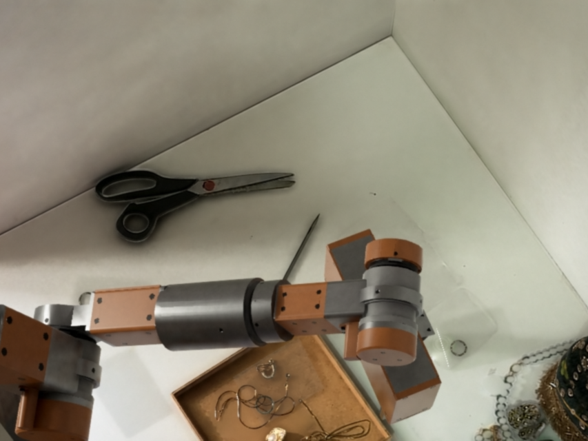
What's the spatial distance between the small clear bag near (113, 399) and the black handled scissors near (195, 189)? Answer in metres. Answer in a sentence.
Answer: I get 0.250 m.
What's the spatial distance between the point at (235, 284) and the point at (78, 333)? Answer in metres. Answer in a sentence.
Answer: I get 0.160 m.
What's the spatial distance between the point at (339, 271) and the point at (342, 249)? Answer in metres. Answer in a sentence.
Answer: I get 0.022 m.
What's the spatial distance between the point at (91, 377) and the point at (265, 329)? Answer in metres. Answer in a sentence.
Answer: I get 0.176 m.
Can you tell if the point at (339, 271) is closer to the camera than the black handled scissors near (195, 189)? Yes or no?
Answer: Yes.
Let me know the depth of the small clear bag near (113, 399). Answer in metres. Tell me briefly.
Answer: Around 1.332 m.
